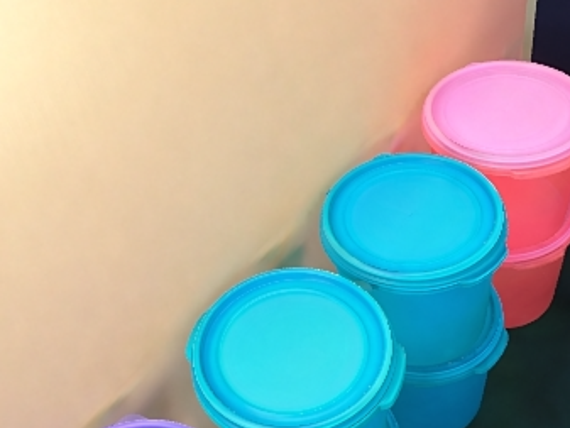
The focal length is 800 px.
### Could you estimate how far the blue lid near (335, 367) is from the camera? Use a full sentence.
The range from the camera to the blue lid near (335, 367) is 81.5 cm.

### Please tell me the depth of the spot at (547, 78) as seen from the camera. Use a full sentence.
Relative to the camera, the spot at (547, 78) sits at a depth of 109.5 cm.

### Work out how far the spot at (545, 5) is from the camera's viewpoint. Use a full sentence.
The camera is separated from the spot at (545, 5) by 125.5 cm.

### The spot at (447, 120) is how far from the camera? Use a full sentence.
Looking through the camera, the spot at (447, 120) is about 106.2 cm away.

### What distance separates the spot at (560, 151) from the camera? Use a full sentence.
The camera depth at the spot at (560, 151) is 98.7 cm.

### In three-dimensional space, how far apart are the spot at (337, 279) and the blue lid near (335, 367)? Use a full sentence.
The real-world distance between the spot at (337, 279) and the blue lid near (335, 367) is approximately 10.7 cm.

### Could you estimate how far the spot at (562, 330) is from the camera? Use a full sentence.
The z-distance from the camera to the spot at (562, 330) is 124.9 cm.

